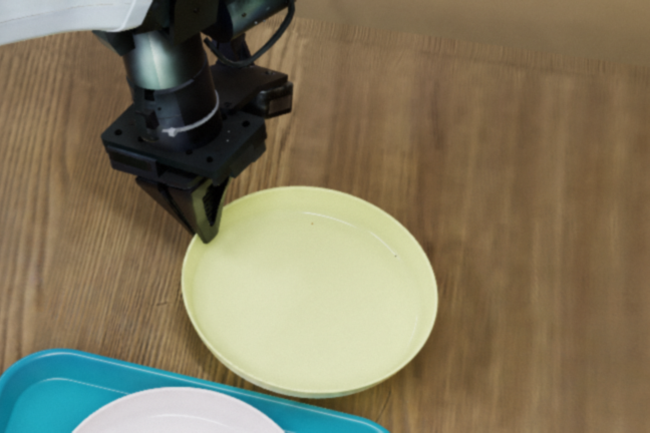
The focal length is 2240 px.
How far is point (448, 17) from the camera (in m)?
1.811
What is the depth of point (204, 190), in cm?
156.0
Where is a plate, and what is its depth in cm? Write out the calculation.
Location: (353, 302)
Endpoints: (182, 292), (437, 292)
Span in pixels = 437 - 182 = 255 px
Real span ≈ 18.3 cm
Distance = focal length × real span / span in pixels = 2240 × 18.3 / 255 = 160.8 cm
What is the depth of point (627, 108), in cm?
179.1
